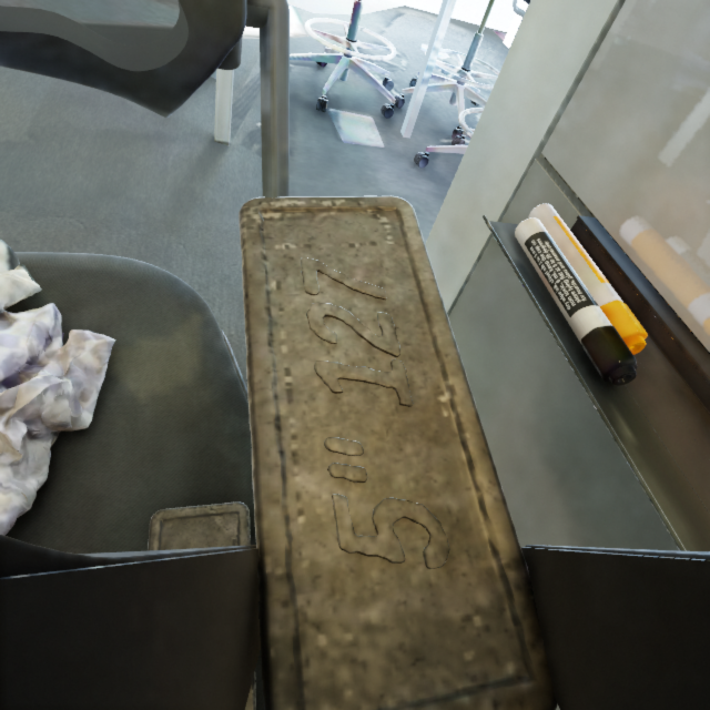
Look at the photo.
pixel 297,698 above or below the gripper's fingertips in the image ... below
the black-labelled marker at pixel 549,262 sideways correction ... 4.0 inches to the right
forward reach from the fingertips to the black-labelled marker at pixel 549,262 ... 7.6 inches
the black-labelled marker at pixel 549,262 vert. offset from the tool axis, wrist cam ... 1.0 inches up
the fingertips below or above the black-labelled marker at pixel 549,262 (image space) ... below
